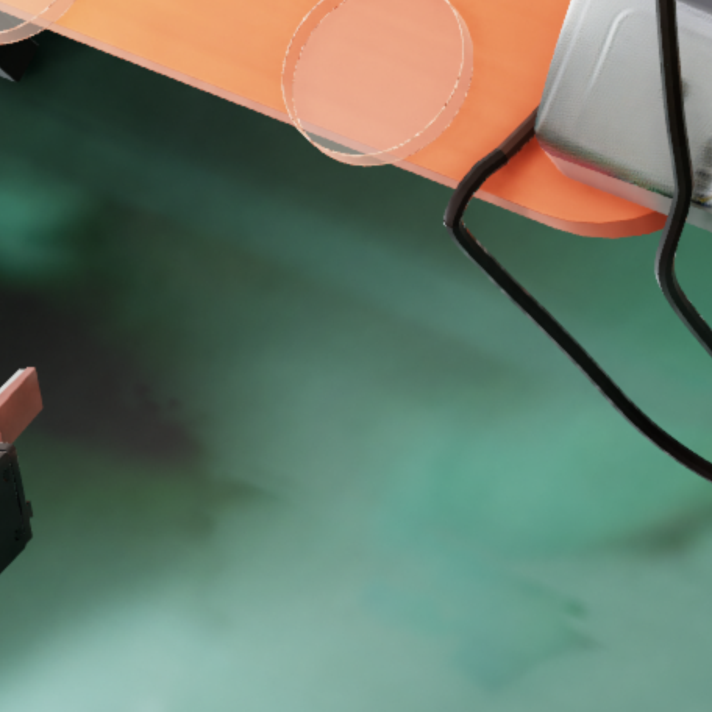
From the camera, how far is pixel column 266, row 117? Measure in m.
3.25 meters
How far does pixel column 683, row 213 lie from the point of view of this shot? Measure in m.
2.22 meters
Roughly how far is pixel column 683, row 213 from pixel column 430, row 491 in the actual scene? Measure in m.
0.91 meters
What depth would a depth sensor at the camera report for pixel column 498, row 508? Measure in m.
3.09 meters
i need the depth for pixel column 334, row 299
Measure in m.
3.18 meters
